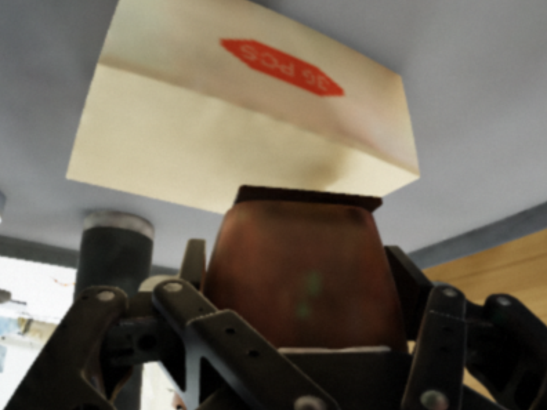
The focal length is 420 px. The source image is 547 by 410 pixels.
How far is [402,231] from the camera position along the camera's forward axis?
39.5cm

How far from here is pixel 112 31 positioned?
0.384 ft

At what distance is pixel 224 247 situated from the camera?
0.455 feet

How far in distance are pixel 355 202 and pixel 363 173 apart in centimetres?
2.6

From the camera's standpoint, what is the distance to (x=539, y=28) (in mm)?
155

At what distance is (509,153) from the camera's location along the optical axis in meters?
0.255

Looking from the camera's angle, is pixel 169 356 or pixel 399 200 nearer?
pixel 169 356

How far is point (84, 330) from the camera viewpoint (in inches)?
3.42

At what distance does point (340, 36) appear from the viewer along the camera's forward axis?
0.175 meters

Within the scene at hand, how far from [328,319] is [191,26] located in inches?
4.24

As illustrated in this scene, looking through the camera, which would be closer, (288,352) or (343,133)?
(288,352)

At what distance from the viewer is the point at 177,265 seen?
531 millimetres

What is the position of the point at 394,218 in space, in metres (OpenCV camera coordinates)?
(0.110, 0.011, 0.367)

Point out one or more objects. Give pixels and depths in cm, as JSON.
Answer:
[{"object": "cream box", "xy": [236, 91], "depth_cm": 13.4}]

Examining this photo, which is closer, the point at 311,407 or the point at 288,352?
the point at 311,407

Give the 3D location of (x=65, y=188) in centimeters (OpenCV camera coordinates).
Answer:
(-17.3, -1.6, 31.8)

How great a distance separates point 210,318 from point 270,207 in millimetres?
59

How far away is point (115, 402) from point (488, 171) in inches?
13.49
